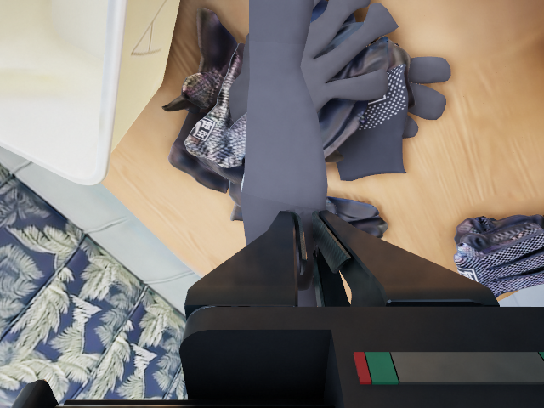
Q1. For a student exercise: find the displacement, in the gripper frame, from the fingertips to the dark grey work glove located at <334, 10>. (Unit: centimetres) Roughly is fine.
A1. right by 4 / up by 6 / forward by 22

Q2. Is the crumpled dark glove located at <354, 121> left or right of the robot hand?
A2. right

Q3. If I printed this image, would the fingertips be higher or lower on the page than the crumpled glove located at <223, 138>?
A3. lower

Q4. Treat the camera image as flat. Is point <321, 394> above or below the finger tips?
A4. below

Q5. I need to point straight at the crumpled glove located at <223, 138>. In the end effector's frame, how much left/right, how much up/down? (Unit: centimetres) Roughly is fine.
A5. left by 6 / down by 5

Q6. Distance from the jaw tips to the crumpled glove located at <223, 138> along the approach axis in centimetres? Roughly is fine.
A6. 24

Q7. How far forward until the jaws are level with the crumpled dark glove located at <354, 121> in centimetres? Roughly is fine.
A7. 23

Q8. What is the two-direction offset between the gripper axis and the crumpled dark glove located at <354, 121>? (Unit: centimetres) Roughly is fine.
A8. right by 7 / down by 3

